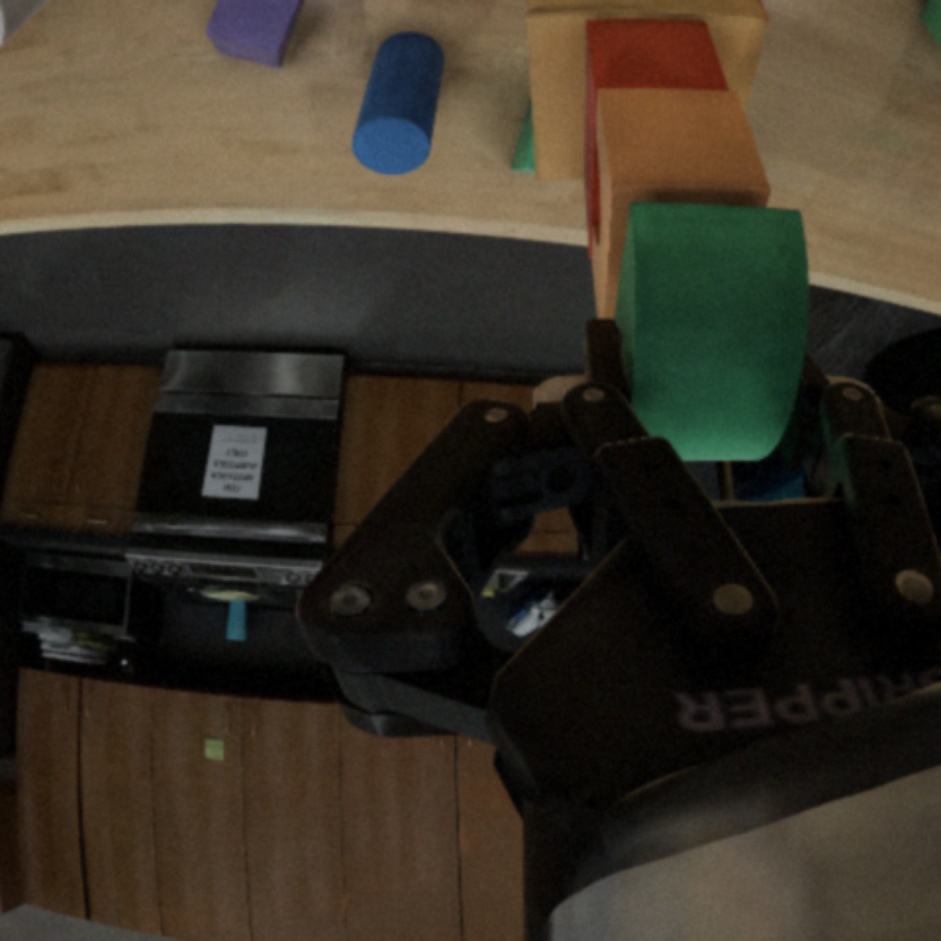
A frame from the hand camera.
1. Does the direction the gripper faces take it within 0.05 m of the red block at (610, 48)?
no
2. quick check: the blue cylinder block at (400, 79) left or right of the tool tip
left
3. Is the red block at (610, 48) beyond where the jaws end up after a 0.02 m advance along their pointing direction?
yes
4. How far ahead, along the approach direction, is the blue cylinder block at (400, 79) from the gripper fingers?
about 0.177 m
